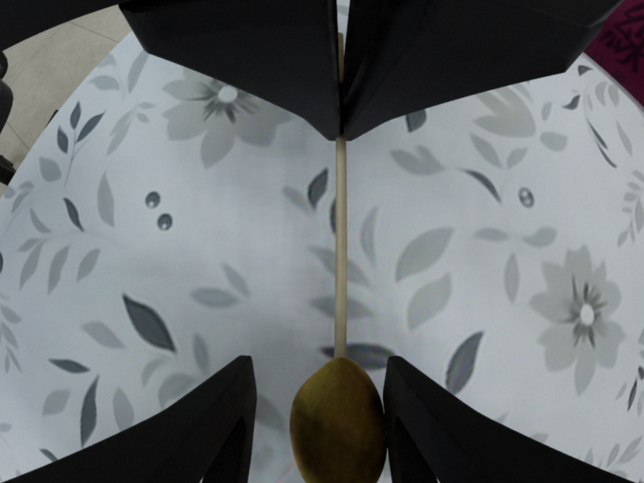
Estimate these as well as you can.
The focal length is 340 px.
ok so the surface at <327, 155> and the olive at pixel <342, 391>, which one is further away from the camera in this shot
Reply in plain English. Answer: That would be the surface at <327, 155>.
Camera-to-surface at <421, 352> range? Reply in plain English. Answer: 135 millimetres from the camera.
what is distance of the surface at <495, 158> to the camera
Reply in plain English. Answer: That's 155 millimetres.
